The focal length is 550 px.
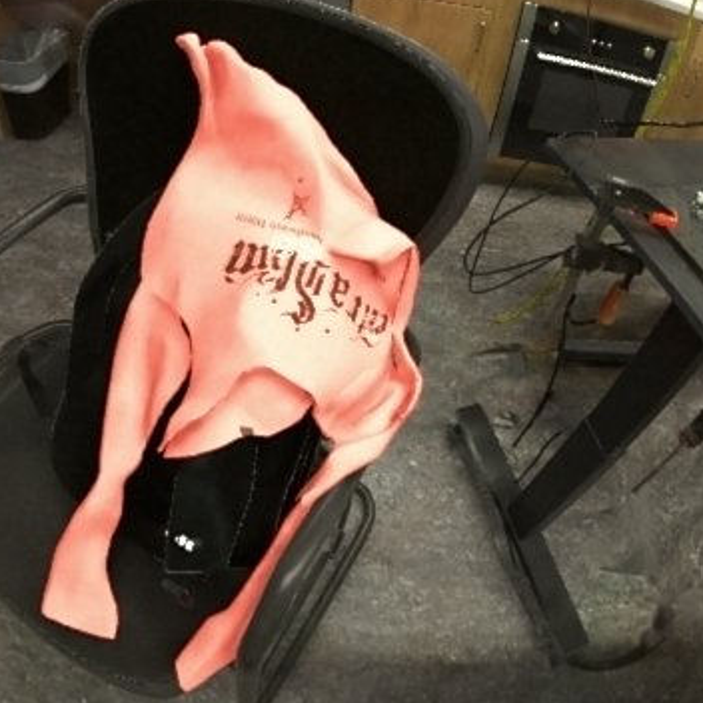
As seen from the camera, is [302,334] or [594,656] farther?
[594,656]

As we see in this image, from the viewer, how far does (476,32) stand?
5.010ft

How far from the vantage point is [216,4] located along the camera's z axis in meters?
0.531

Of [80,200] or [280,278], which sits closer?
[280,278]

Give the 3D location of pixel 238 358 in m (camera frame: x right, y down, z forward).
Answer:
(-0.093, 0.007, 0.450)

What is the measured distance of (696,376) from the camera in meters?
1.529

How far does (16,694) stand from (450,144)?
1.187 m

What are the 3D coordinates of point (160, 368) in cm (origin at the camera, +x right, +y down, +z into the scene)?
(-18.8, 2.0, 52.6)

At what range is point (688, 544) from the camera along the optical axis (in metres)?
1.179

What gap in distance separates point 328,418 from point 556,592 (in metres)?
0.809

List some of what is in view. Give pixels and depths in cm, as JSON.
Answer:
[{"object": "coral-red sweatshirt", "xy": [288, 222], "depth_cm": 49.0}]

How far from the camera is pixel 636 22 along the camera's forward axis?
143.5cm

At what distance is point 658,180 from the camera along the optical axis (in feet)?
2.141

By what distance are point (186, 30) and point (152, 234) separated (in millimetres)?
255

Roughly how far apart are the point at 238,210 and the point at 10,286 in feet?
4.245

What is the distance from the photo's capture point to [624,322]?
5.386 feet

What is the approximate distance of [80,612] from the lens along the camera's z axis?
566 millimetres

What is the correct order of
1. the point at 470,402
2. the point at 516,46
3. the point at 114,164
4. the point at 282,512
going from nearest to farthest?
the point at 282,512 → the point at 114,164 → the point at 470,402 → the point at 516,46
